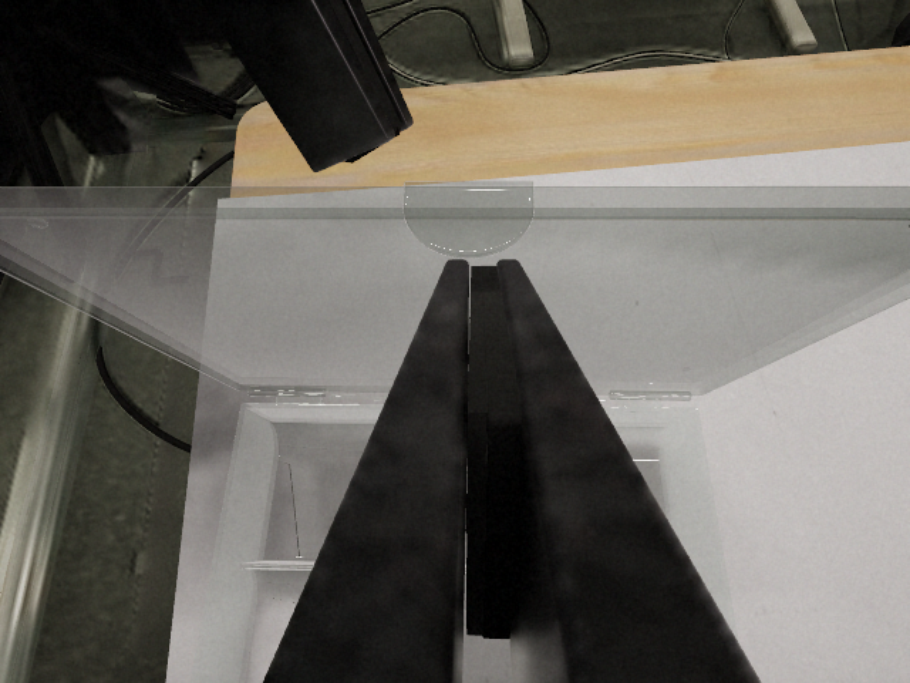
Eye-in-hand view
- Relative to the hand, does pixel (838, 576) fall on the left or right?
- Right
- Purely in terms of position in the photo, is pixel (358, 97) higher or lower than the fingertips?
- Higher
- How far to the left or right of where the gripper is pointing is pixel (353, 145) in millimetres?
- 33 mm left
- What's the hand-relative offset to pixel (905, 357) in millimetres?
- 214 mm right / 66 mm down / 139 mm forward
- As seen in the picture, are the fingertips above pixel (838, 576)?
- Yes
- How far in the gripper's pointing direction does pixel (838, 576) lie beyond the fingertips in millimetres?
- 69 mm
